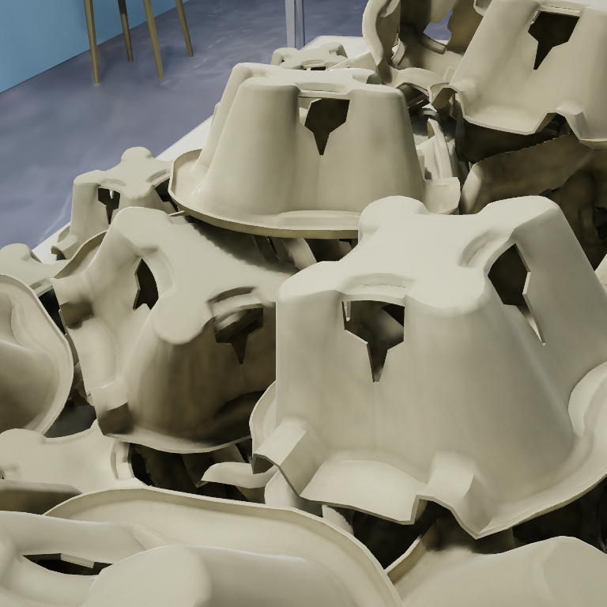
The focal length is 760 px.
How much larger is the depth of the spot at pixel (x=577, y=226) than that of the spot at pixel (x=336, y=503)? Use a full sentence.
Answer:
Subtracting the depth of the spot at pixel (x=336, y=503) from that of the spot at pixel (x=577, y=226) gives 19 cm.
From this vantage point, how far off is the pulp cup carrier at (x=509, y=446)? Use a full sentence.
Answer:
The pulp cup carrier at (x=509, y=446) has a depth from the camera of 17 cm.
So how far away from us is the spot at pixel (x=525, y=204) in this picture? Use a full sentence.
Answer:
The spot at pixel (x=525, y=204) lies at roughly 20 cm from the camera.
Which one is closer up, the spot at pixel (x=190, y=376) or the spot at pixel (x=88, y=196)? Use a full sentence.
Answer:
Between the spot at pixel (x=190, y=376) and the spot at pixel (x=88, y=196), the one closer to the camera is the spot at pixel (x=190, y=376).
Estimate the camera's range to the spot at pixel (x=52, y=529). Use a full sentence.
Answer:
The spot at pixel (x=52, y=529) lies at roughly 15 cm from the camera.
